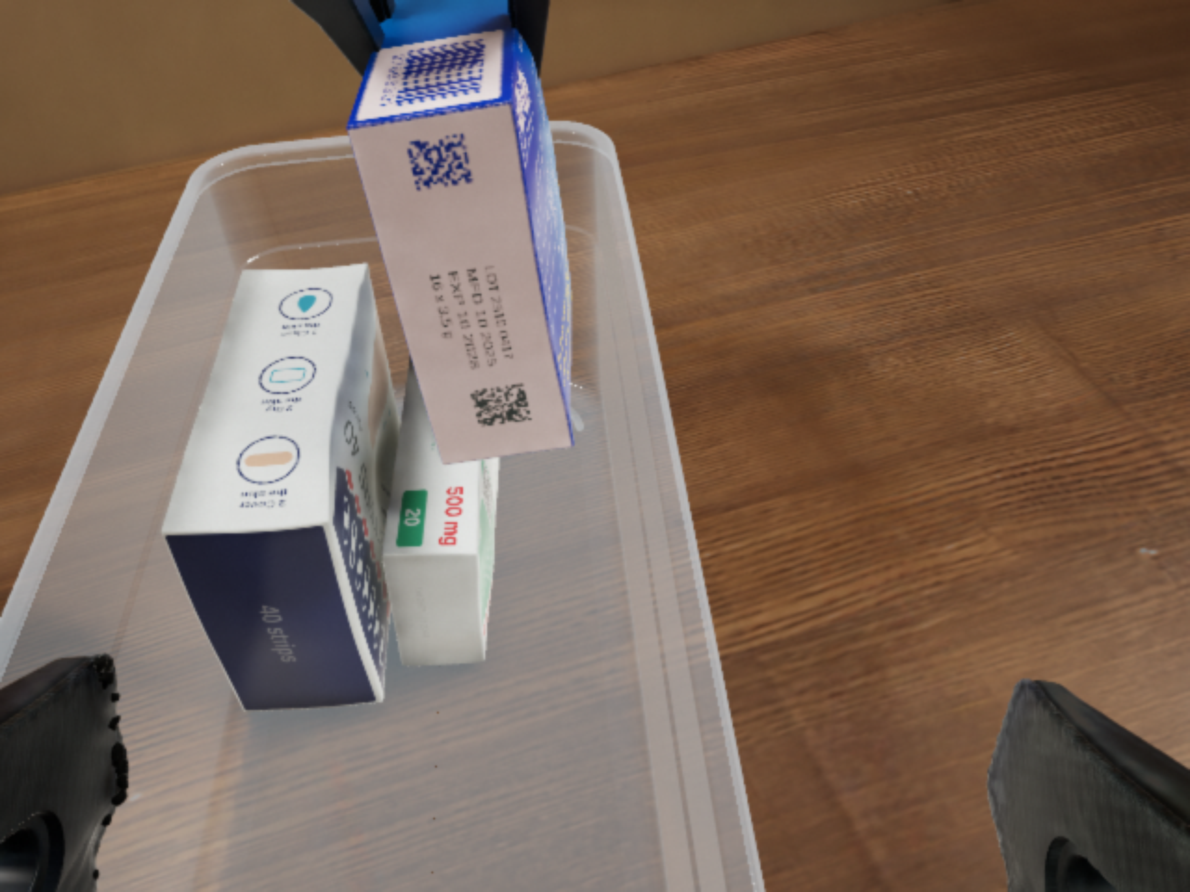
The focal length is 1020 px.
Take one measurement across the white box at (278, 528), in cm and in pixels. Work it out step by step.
True span ~ 12.7 cm
Edge pixels: (268, 709), (293, 269)
Span in the image = sqrt((293 - 268)**2 + (709 - 269)**2) = 441 px
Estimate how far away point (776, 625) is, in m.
0.30
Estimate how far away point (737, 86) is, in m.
0.57
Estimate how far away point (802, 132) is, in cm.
52.7
